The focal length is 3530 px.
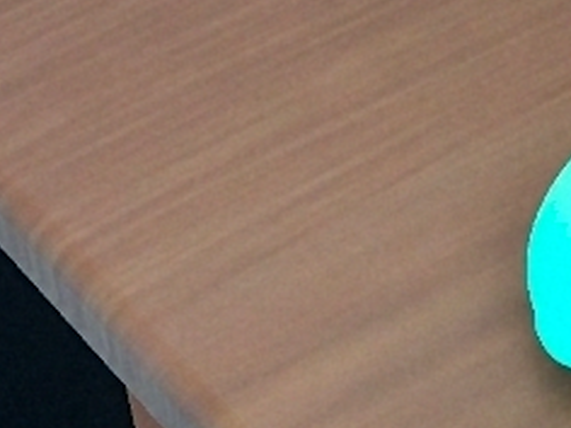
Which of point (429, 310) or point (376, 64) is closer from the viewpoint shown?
point (429, 310)

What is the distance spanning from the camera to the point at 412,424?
20.82 inches

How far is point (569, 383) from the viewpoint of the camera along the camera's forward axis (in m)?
0.533

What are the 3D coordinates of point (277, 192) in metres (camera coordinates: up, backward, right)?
(0.003, -0.564, -0.001)

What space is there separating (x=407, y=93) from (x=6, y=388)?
45.8cm

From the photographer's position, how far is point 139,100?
58.1 centimetres

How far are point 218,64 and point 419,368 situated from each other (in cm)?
7.6

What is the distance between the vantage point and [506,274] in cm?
54.9

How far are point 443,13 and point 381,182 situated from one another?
41mm

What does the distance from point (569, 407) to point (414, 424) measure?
2.3 cm

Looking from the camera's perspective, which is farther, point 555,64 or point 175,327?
point 555,64

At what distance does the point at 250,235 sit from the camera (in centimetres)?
55.8

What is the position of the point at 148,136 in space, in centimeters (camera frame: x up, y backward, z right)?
(1.3, -57.5, -2.2)

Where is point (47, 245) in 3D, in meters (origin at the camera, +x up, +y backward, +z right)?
(-0.005, -0.561, -0.038)

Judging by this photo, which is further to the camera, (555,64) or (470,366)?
(555,64)

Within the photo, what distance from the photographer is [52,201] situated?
0.565m

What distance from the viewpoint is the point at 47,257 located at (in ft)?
1.840

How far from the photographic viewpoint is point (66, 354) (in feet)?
3.368

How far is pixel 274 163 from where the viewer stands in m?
0.569

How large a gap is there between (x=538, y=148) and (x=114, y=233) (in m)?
0.070

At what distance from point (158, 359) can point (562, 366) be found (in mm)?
62
